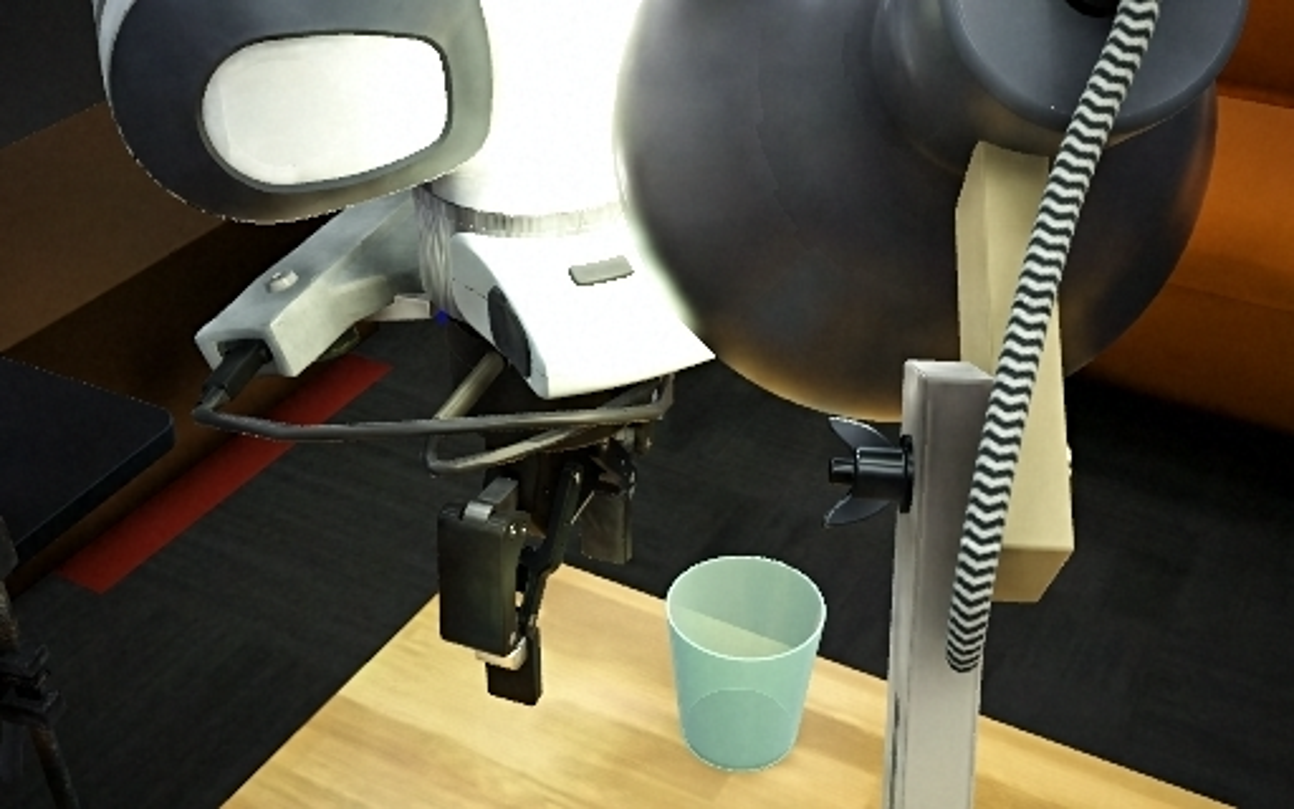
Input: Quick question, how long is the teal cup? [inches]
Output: 4.1 in
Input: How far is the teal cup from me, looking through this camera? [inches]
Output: 28.8 in
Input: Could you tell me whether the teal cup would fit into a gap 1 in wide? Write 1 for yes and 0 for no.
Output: 0
